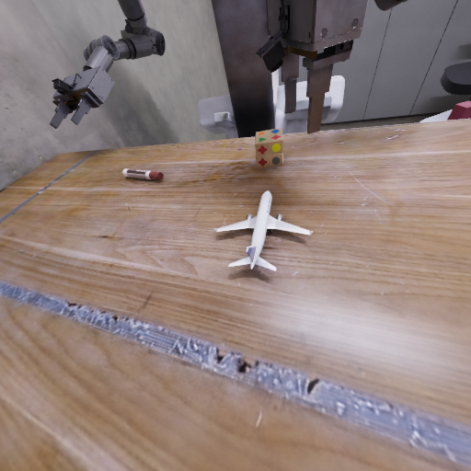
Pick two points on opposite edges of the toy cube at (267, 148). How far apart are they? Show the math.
Actual size ≈ 4.8 cm
Opposite edges: (255, 149), (283, 147)
Size in pixels = √((283 − 255)² + (149 − 147)²) = 28 px
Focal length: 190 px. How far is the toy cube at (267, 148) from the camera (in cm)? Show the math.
Distance = focal length × actual size / size in pixels = 190 × 4.8 / 28 = 32.6 cm
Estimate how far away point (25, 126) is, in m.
0.665
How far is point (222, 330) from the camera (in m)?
0.199
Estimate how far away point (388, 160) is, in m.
0.313
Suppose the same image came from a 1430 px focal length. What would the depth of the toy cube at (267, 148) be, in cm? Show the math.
Distance = focal length × actual size / size in pixels = 1430 × 4.8 / 28 = 245.1 cm
